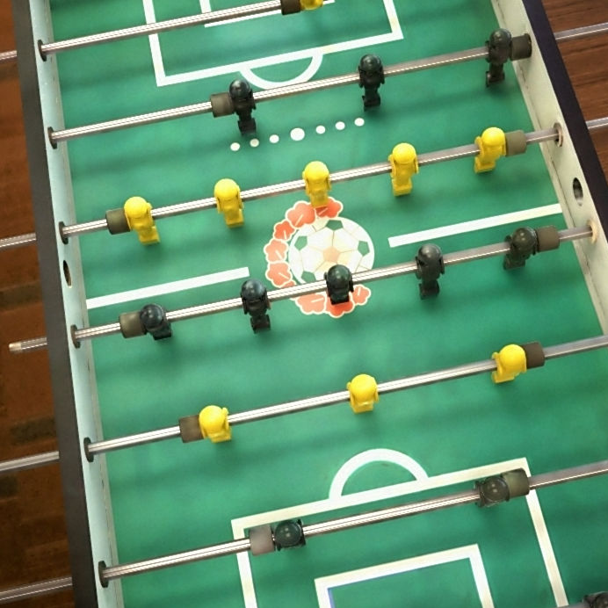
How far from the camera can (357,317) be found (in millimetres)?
1248

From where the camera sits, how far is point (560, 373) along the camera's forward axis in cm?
120.4

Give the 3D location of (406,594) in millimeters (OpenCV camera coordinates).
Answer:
(124, 351, 1113)

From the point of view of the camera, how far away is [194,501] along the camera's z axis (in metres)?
1.17

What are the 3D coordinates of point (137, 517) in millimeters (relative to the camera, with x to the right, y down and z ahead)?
(-210, 268, 1164)

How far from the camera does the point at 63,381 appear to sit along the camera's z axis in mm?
1120

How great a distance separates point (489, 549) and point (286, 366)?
0.35m

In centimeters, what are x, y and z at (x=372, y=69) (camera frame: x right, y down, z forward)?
(9.5, -32.1, 127.2)

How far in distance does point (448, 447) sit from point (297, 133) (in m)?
0.51

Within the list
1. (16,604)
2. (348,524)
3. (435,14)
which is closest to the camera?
(348,524)

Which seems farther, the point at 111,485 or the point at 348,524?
the point at 111,485

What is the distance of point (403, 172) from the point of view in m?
1.23

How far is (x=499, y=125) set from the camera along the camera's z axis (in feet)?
4.42

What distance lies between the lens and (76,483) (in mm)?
1073

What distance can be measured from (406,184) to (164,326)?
388mm

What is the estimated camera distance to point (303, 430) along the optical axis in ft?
3.92

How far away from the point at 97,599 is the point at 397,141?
2.441 feet

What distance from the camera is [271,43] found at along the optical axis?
142.1cm

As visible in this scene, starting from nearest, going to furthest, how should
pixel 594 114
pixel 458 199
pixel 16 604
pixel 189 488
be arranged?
pixel 189 488, pixel 458 199, pixel 16 604, pixel 594 114

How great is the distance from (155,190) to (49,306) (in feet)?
0.87

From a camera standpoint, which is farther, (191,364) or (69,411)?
(191,364)

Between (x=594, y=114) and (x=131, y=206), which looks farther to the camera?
(x=594, y=114)

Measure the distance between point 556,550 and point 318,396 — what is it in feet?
1.14
